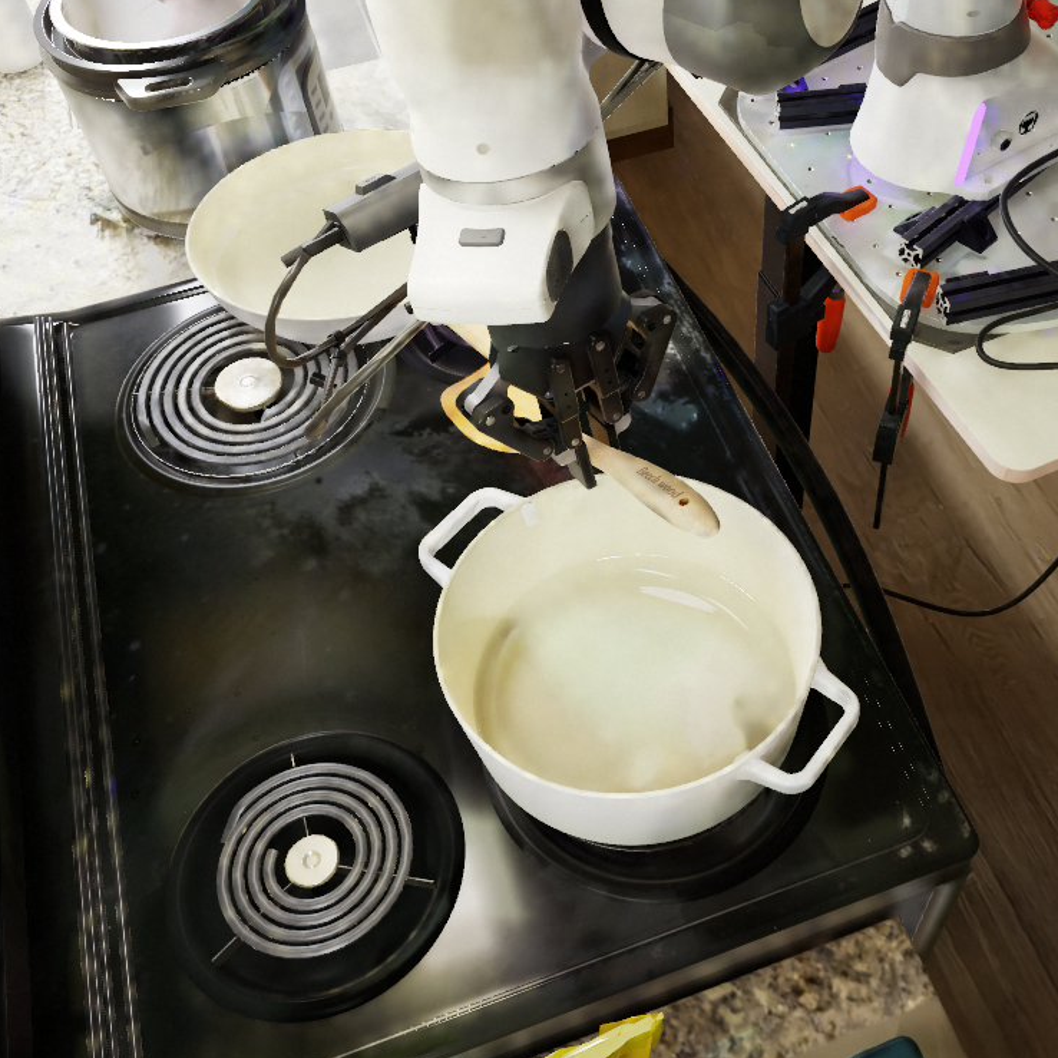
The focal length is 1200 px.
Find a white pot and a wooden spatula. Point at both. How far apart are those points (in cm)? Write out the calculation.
White pot: pixel (667, 714), depth ≈ 81.0 cm
Wooden spatula: pixel (677, 492), depth ≈ 62.5 cm
Offset in the image plane ≈ 14.4 cm
Depth offset = 81.0 - 62.5 = 18.5 cm
Distance = √(offset in the image plane² + depth offset²) = √(14.4² + 18.5²) = 23.4 cm
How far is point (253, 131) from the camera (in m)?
1.161
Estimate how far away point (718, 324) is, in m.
1.160
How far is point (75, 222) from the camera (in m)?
1.274
